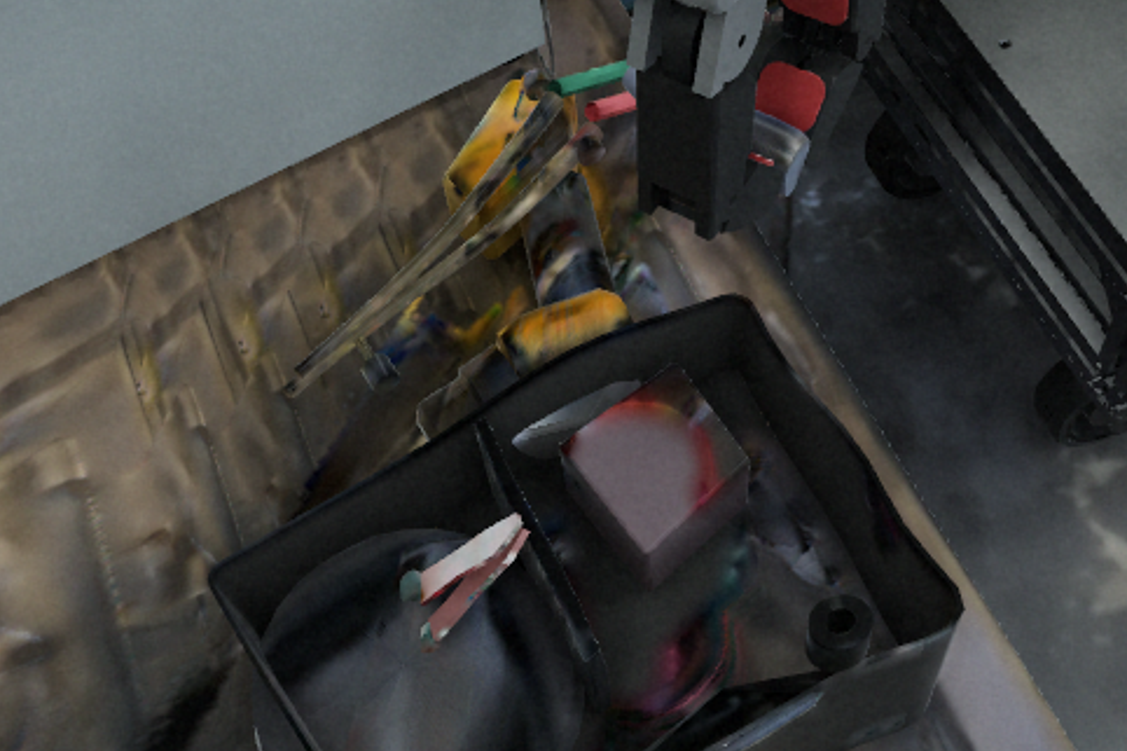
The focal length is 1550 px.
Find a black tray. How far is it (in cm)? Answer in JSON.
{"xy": [723, 644], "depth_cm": 78.8}
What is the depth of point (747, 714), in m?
0.696
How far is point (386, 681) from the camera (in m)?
0.775
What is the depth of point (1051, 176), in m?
1.191
